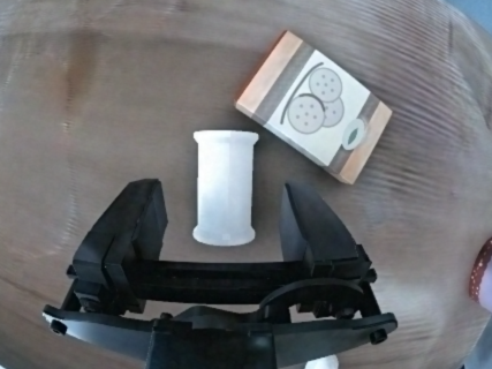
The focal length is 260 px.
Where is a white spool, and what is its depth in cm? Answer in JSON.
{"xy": [227, 218], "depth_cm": 10.9}
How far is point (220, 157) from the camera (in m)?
0.108
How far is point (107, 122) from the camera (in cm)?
13.4
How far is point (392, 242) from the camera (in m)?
0.140
